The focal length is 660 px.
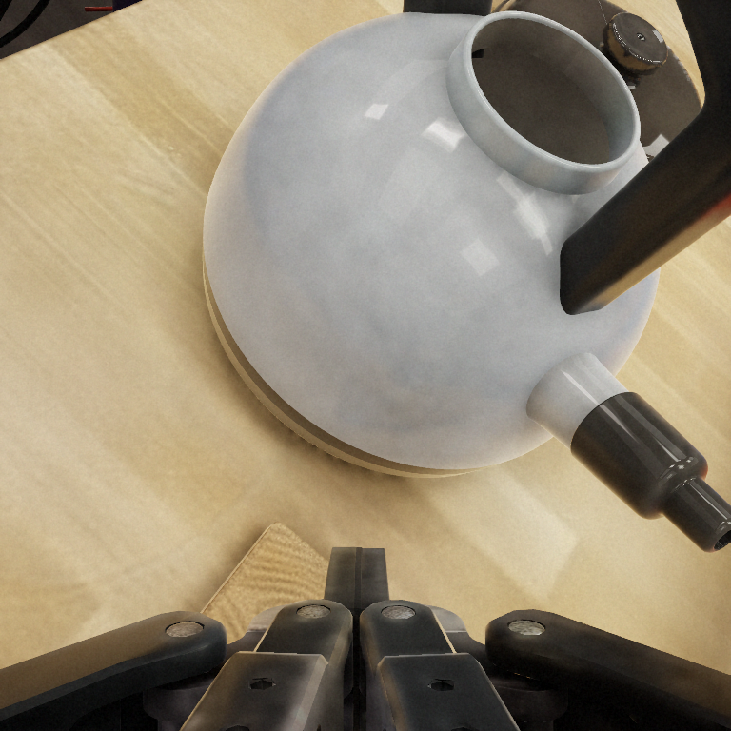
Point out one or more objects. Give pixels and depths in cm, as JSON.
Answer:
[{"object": "grey kettle", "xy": [417, 296], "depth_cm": 14.5}]

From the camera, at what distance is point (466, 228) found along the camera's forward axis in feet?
0.465

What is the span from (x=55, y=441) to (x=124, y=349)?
3.2 cm

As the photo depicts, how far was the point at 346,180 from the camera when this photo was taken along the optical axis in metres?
0.146

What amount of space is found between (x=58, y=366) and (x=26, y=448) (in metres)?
0.024

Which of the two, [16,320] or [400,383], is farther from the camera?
[16,320]

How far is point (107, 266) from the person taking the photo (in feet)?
0.644

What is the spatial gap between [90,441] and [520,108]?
6.92 inches

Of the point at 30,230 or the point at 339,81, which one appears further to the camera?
the point at 30,230

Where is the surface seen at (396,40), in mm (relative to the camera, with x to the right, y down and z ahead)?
(7, -78, 158)

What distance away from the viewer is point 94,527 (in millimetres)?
167

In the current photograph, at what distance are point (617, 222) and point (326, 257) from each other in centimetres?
6.2

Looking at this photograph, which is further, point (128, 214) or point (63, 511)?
point (128, 214)

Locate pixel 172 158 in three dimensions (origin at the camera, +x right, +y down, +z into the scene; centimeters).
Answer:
(-6.5, -6.9, 22.0)

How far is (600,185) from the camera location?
0.489 ft

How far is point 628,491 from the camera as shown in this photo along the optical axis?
13.9 cm

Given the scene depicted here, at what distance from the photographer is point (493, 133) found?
13.9cm

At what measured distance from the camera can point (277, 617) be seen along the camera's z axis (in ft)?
0.321
